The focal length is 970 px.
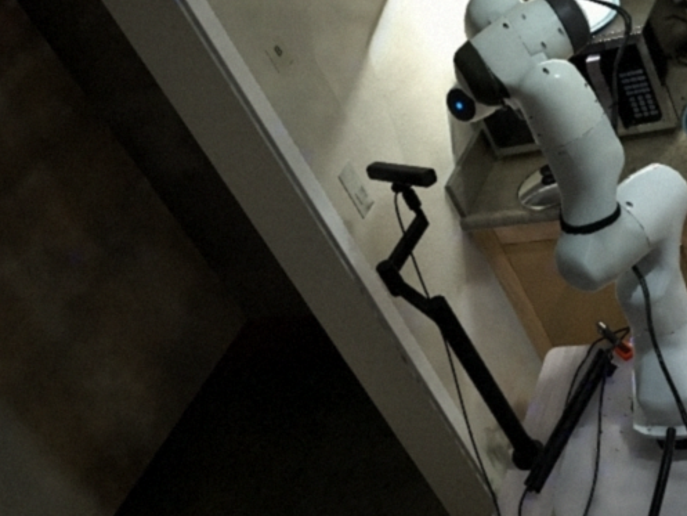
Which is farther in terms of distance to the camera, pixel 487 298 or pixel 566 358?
pixel 487 298

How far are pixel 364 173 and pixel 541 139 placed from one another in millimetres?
713

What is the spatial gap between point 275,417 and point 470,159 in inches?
61.92

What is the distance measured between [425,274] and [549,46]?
2.954 ft

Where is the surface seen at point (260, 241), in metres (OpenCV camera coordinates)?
(-0.326, -0.066, 3.870)

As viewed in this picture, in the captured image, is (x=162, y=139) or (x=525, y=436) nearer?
(x=525, y=436)

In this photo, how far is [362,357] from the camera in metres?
2.220

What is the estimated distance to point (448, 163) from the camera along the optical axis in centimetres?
237.5

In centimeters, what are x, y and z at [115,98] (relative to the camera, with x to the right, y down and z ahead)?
(-84.1, -58.9, 365.3)

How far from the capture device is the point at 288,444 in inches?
136.74

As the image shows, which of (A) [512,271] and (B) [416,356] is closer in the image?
(B) [416,356]

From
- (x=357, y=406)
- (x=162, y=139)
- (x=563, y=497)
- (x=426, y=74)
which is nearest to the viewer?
(x=563, y=497)

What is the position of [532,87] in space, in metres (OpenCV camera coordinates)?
(0.274, -0.247, 1.396)

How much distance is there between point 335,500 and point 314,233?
1413 mm

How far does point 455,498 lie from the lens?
2.475 metres

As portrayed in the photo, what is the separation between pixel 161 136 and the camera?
368.8cm

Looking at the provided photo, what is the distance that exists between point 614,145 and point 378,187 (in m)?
0.778

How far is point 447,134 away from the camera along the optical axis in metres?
2.381

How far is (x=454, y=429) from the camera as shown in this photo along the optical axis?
89.70 inches

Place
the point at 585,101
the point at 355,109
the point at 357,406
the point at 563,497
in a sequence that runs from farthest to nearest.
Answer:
the point at 357,406 > the point at 355,109 > the point at 563,497 > the point at 585,101

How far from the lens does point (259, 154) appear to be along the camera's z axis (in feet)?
6.227

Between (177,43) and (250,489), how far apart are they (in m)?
1.990

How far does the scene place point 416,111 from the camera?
228.3 cm
